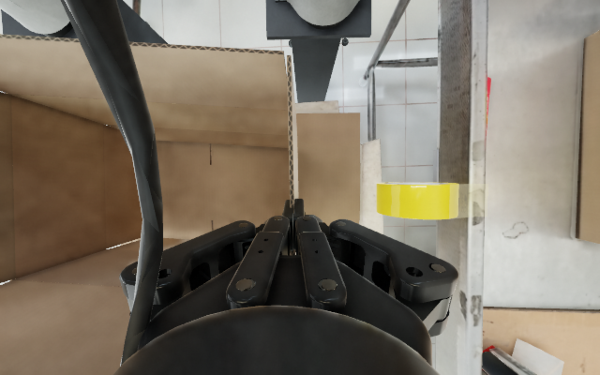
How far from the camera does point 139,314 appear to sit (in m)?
0.063

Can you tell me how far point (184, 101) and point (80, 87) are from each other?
9.8 cm

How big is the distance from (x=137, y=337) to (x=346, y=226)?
9.1 cm

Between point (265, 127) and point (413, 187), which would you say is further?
point (265, 127)

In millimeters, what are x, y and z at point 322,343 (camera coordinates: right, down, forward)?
(3, 22, 31)

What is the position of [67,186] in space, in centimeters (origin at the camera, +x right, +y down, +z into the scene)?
(-34.0, -0.2, 32.9)

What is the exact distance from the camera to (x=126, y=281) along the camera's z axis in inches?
3.12

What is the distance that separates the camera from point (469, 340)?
0.307m

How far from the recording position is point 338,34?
1.618ft

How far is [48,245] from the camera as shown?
0.302m

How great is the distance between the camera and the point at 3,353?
0.171m

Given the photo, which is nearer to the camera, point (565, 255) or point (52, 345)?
point (52, 345)

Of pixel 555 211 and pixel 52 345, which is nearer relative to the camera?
pixel 52 345

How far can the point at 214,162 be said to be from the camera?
0.510m

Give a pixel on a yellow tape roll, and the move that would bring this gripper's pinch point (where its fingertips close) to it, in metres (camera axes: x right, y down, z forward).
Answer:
[462, 200], offset (0.210, -0.002, 0.113)

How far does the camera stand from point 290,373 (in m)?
0.027

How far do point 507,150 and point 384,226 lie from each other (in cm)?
87.4

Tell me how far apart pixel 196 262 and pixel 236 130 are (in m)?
0.317
